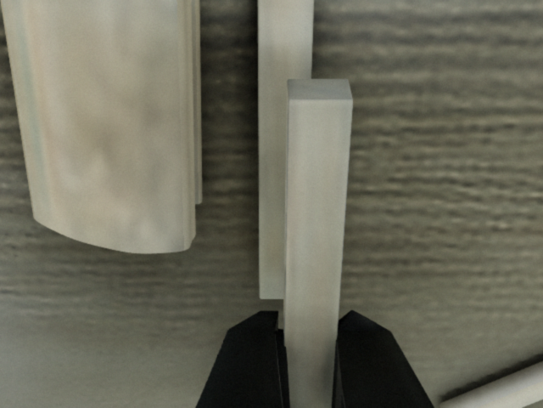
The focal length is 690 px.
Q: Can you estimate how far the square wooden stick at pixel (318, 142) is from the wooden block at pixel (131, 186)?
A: approx 0.036m
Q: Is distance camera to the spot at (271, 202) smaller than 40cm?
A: Yes.
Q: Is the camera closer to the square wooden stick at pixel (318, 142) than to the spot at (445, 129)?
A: Yes.
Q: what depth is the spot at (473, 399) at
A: I'd say 0.182m.
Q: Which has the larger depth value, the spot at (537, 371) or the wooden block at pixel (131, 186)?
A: My answer is the spot at (537, 371).
